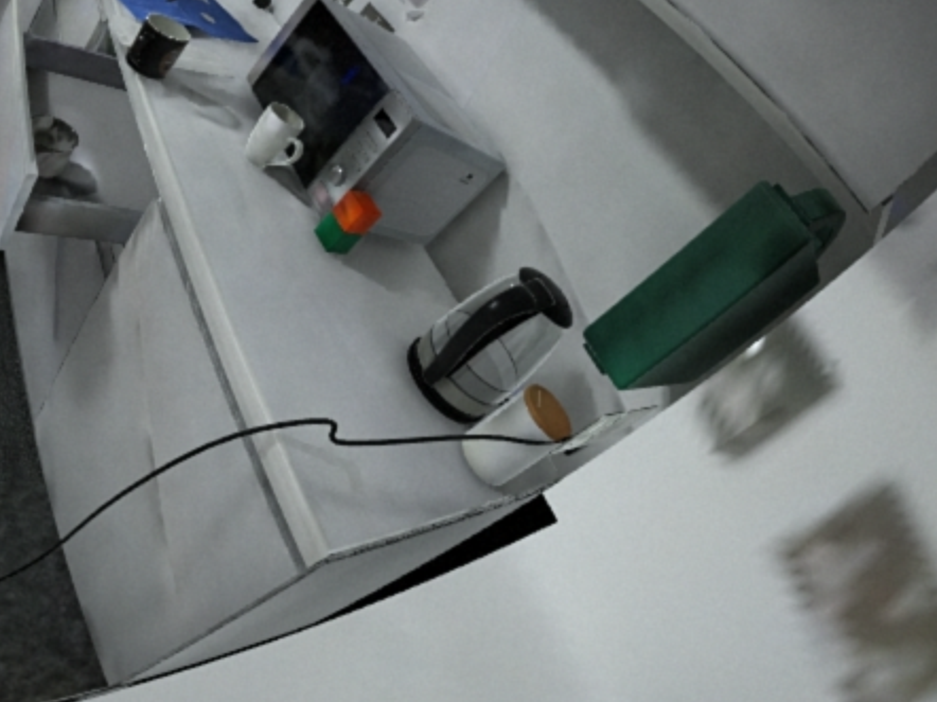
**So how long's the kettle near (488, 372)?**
approx. 234 mm

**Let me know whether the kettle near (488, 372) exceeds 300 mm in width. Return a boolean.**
false

